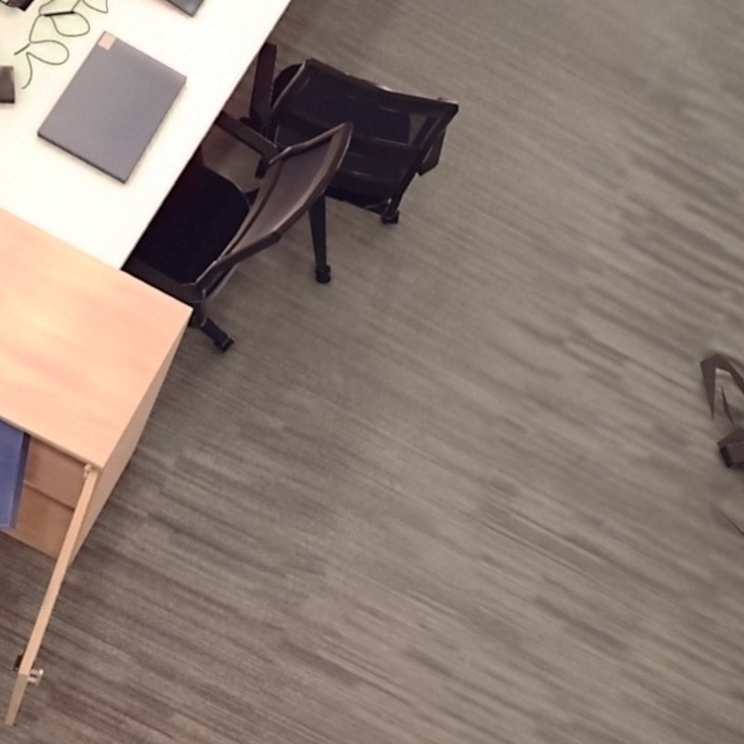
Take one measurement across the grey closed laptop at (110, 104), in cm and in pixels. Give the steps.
True size ≈ 24.3 cm
Edges: (70, 81), (156, 132)
Apparent size = sqrt((156 - 70)^2 + (132 - 81)^2) = 100 px
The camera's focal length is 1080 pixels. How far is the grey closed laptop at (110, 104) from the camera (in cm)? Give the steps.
Distance from the camera = focal length * true size / apparent size = 1080 * 24.3 / 100 = 262.4 cm
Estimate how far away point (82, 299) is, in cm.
225.9
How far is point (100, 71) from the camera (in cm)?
265.3
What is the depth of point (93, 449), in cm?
213.5
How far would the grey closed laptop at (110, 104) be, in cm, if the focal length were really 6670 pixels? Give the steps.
Distance from the camera = focal length * true size / apparent size = 6670 * 24.3 / 100 = 1620.8 cm
